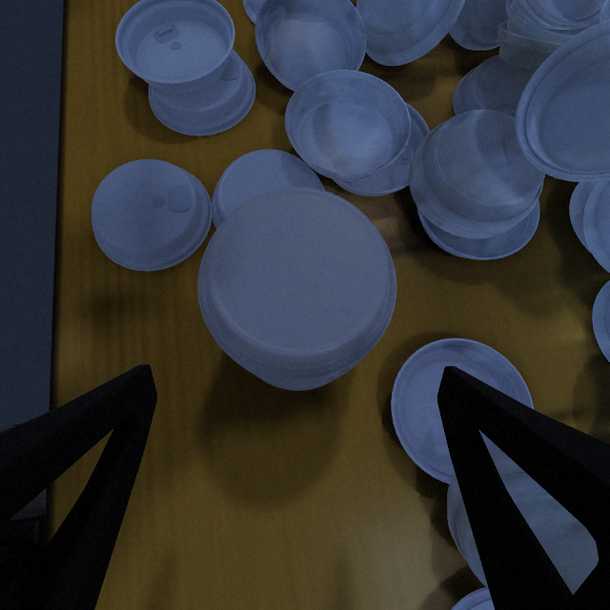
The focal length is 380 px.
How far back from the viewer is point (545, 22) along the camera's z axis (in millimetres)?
252

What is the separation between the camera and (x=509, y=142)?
0.236 meters

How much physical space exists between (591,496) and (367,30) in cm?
32.8

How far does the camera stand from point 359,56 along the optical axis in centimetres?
29.2

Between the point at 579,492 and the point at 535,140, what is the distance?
0.762ft

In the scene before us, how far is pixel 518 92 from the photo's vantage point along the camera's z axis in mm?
282

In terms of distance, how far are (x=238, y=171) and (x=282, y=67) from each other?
103mm

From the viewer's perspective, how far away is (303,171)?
0.863 feet

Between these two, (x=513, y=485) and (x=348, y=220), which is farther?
(x=513, y=485)

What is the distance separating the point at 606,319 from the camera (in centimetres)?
24.8

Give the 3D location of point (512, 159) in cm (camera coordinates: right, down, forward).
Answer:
(12.8, -9.0, 23.2)

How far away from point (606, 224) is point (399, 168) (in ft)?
0.448

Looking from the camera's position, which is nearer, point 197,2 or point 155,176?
point 155,176

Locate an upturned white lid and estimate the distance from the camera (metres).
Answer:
(200, 32), 0.290 metres

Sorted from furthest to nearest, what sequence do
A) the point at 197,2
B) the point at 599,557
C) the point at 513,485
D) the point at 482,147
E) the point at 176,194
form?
the point at 197,2, the point at 176,194, the point at 482,147, the point at 513,485, the point at 599,557

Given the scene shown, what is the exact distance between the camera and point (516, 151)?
0.234 meters

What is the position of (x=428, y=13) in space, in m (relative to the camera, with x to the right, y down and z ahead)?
(0.085, -0.201, 0.259)

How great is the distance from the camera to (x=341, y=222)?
0.493ft
